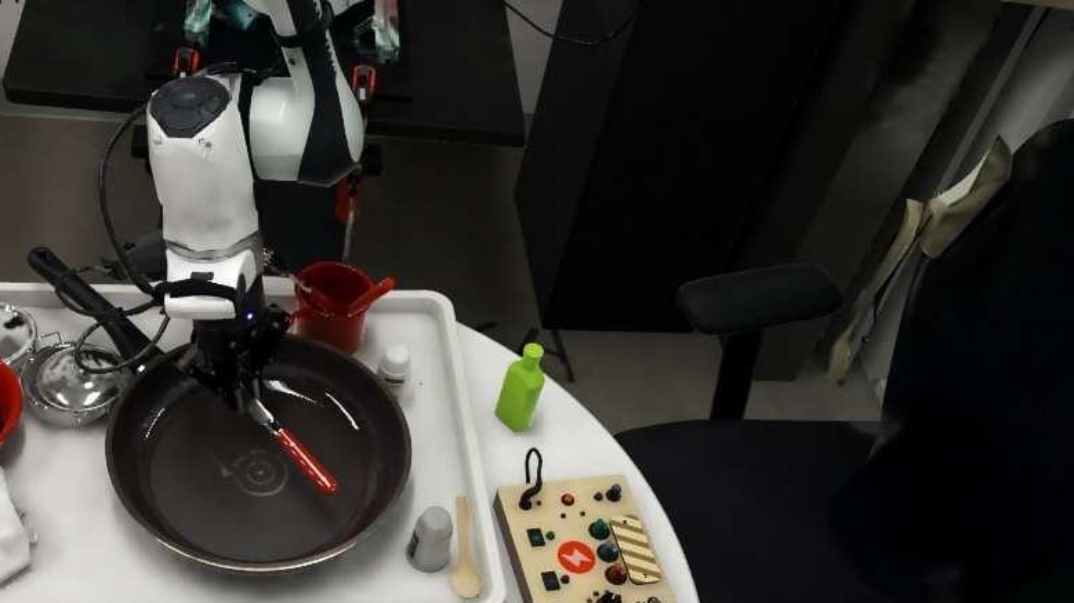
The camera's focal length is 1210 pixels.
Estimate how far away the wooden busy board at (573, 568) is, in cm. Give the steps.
Actual span ≈ 15.3 cm
Endpoints: (517, 586), (652, 544)
Span in the image = √((652 - 517)² + (586 - 544)²) = 141 px
Distance = focal length · actual span / span in the image = 1210 · 15.3 / 141 = 131.3 cm
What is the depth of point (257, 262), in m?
1.122
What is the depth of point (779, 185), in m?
2.323
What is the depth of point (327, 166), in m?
1.103
